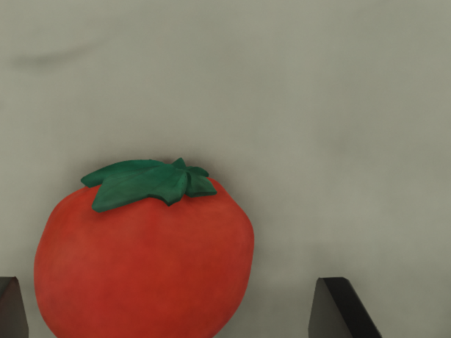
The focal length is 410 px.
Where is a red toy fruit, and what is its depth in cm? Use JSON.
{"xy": [111, 256], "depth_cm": 8.3}
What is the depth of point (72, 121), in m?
0.118
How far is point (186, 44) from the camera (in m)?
0.110
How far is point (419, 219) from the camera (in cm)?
13.6
